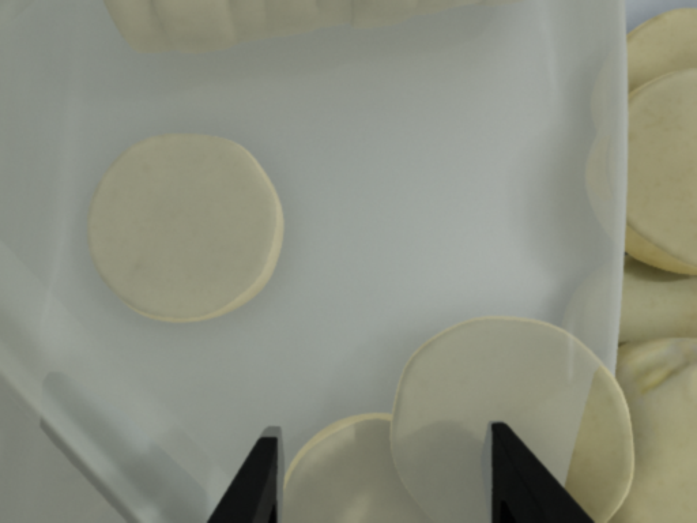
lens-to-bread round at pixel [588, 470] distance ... 11.1 centimeters.
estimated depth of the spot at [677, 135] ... 13.2 centimeters.
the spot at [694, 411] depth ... 12.3 centimeters.
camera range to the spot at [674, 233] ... 12.9 centimeters.
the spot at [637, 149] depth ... 13.2 centimeters.
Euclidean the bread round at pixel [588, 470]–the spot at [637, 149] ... 7.8 centimeters.
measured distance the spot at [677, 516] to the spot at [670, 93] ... 10.1 centimeters.
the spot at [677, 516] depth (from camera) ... 12.0 centimeters.
